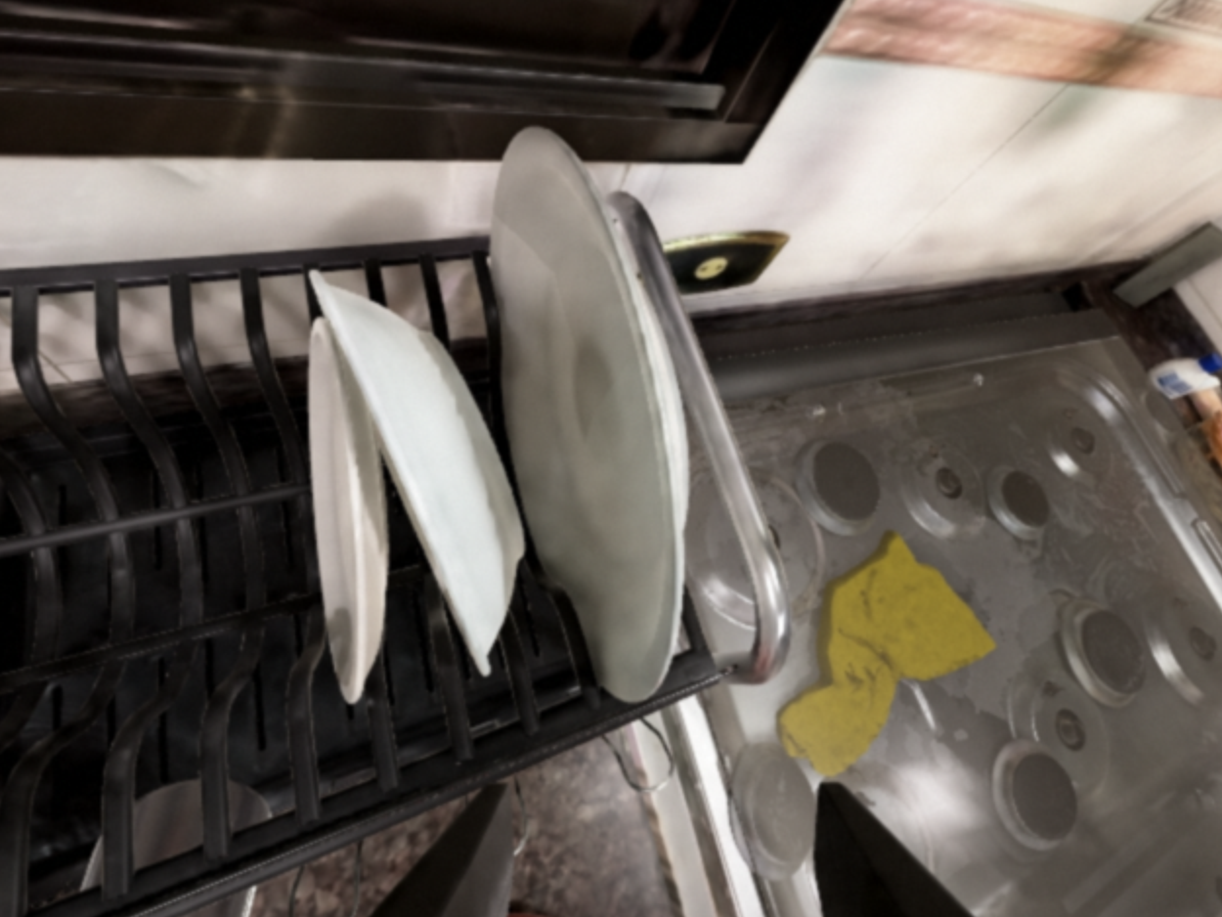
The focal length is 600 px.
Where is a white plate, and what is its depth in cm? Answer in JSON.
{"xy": [579, 421], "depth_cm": 30.7}
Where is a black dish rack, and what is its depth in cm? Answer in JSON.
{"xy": [538, 720], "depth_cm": 25.4}
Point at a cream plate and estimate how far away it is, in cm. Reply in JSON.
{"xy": [358, 616], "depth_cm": 20.1}
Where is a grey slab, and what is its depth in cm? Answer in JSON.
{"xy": [1209, 247], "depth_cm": 85.1}
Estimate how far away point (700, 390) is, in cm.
27.9
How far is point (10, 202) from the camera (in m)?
0.259
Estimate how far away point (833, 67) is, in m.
0.346
